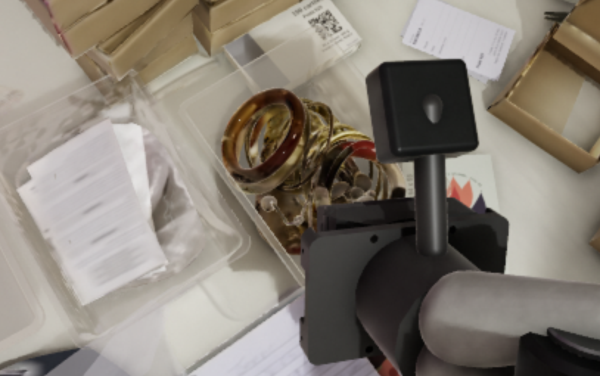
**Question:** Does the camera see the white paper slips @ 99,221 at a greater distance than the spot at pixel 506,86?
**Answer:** no

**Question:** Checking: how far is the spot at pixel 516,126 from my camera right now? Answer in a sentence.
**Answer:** The spot at pixel 516,126 sits about 22.1 inches away.

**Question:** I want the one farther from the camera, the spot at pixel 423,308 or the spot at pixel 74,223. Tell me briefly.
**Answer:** The spot at pixel 74,223, by depth.

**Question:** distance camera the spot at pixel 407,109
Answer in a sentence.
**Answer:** The depth is 12.7 inches.

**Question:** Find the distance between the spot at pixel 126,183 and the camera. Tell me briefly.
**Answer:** About 19.3 inches from the camera.

